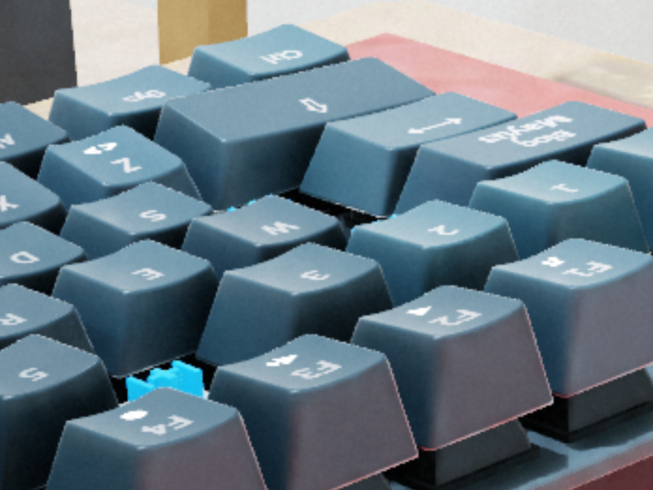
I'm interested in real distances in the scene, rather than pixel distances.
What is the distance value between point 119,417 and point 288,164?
0.105m

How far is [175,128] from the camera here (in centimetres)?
42.2

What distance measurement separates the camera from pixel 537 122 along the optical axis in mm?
410

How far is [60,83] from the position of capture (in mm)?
694

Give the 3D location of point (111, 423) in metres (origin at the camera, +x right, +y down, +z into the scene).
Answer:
(-0.022, 0.018, 0.319)

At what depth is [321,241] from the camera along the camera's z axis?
37.7cm

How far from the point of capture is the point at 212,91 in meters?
0.429

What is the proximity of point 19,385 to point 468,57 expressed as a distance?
241 millimetres

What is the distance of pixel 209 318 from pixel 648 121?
0.579 ft

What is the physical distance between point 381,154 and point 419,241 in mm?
45

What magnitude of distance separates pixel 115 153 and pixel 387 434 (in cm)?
9.6

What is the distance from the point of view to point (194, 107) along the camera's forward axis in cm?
42.3

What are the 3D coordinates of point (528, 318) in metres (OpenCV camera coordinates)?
(0.022, 0.008, 0.340)

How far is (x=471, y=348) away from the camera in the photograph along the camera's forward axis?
335 mm

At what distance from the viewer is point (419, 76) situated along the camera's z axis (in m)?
0.553

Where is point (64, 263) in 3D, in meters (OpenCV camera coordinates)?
(-0.032, 0.002, 0.378)

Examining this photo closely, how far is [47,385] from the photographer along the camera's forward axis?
1.089 ft

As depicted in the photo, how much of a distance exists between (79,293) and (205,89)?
7.5 cm
